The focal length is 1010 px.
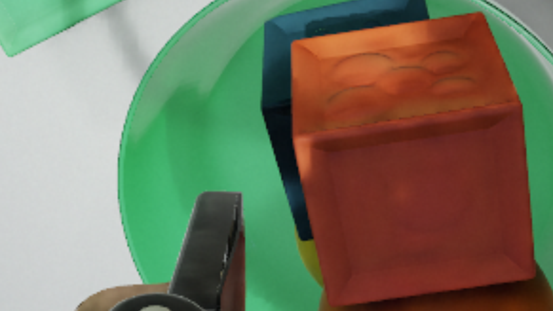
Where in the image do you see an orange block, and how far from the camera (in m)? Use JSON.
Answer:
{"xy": [439, 97], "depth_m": 0.249}

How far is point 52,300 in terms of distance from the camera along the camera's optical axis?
450 mm

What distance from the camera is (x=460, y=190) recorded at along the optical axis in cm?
24.9

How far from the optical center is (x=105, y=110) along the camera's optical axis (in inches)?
15.89

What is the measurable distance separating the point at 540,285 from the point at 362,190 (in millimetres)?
68

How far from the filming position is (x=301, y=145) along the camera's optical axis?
0.24 meters

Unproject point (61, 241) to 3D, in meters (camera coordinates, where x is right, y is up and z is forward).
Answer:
(-0.092, -0.037, 0.436)

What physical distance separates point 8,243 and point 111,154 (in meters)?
0.07

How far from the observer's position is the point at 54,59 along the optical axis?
0.40 meters

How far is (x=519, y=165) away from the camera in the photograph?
0.24 m

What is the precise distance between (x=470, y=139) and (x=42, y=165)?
231 millimetres

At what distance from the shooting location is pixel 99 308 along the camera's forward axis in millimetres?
129

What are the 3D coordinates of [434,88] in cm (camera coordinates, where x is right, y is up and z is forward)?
(4.0, 1.7, 25.2)

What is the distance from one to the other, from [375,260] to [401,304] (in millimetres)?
18

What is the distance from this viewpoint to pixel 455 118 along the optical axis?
0.770 ft
